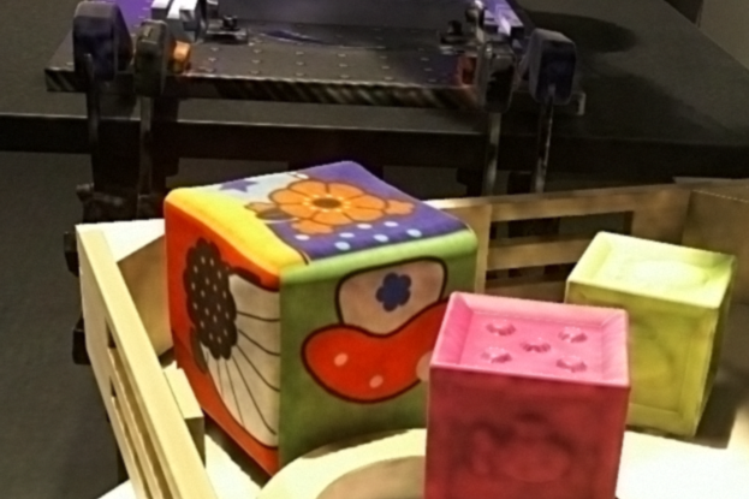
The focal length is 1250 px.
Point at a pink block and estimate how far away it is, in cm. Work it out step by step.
Pixel: (560, 398)
Edge pixels: (426, 408), (625, 429)
Size in the image = √((625 − 426)² + (429 − 408)²) = 200 px
Actual size ≈ 5.4 cm
Depth = focal length × actual size ÷ size in the image = 1250 × 5.4 ÷ 200 = 33.8 cm
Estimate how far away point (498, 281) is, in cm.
54.0
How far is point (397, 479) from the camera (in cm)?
39.5
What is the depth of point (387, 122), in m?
0.686
